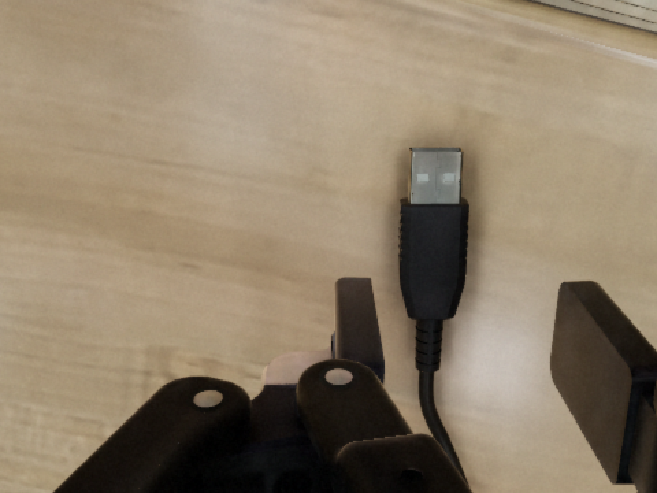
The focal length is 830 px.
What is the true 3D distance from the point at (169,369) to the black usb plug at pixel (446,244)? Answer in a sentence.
It's about 80 millimetres.
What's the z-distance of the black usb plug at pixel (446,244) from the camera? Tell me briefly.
Estimated at 197 millimetres.
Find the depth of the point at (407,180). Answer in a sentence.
The depth is 200 millimetres.
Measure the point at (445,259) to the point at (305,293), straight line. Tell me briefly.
About 37 millimetres, straight-line.
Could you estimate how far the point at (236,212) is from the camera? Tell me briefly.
203 millimetres from the camera.
